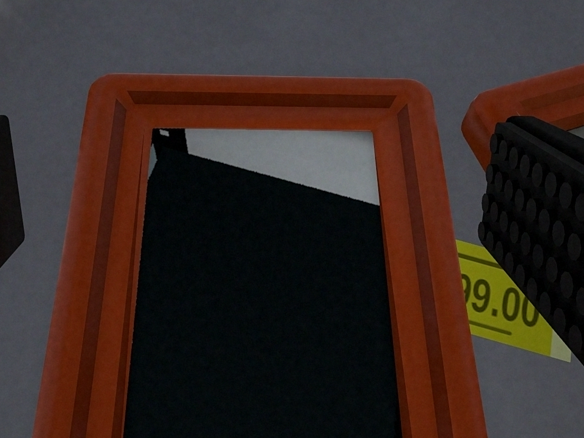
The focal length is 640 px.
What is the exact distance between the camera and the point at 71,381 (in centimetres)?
10.4

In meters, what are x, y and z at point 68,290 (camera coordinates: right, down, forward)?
(-0.039, 0.012, 0.111)

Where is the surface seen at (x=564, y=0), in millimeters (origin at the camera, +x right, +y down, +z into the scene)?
(74, -60, 173)

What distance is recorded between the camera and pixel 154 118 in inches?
5.22

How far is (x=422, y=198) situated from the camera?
0.124 meters

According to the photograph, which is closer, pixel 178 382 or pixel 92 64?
pixel 178 382

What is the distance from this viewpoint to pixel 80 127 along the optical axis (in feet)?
0.474

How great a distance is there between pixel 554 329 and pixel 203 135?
0.262ft

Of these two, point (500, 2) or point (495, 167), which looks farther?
point (500, 2)

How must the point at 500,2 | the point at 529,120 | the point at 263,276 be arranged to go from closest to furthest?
the point at 529,120 < the point at 263,276 < the point at 500,2

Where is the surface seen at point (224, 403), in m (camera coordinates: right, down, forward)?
(-0.011, 0.031, 0.107)

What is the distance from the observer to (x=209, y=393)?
0.108 metres

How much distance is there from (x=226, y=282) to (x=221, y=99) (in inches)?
1.61

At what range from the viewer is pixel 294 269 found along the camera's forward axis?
0.119 m

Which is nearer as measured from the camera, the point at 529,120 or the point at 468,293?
the point at 529,120

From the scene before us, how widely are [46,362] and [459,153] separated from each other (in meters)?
0.097

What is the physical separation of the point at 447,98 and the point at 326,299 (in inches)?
2.59

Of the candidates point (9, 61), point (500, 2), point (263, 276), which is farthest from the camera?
point (500, 2)

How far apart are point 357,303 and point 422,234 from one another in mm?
18

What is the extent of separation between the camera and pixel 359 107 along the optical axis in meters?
0.137

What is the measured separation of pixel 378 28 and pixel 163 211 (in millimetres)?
78

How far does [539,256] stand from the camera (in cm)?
8.1

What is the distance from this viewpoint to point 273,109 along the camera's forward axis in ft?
0.444
